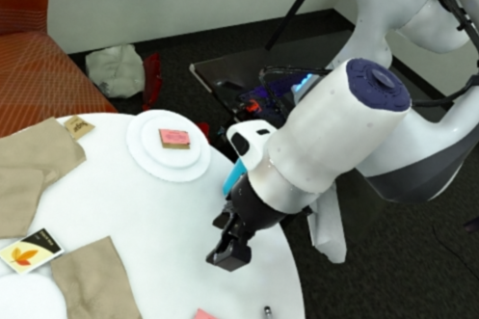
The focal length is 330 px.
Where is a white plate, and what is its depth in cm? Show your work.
Location: (180, 168)
Edge pixels: (128, 126), (207, 165)
Size in the image = sqrt((207 - 128)^2 + (165 - 126)^2) = 88 px
Physical size: about 18.6 cm
Distance = focal length * physical size / size in the image = 330 * 18.6 / 88 = 69.8 cm
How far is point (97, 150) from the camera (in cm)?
61.0
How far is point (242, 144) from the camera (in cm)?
41.0
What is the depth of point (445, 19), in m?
0.64
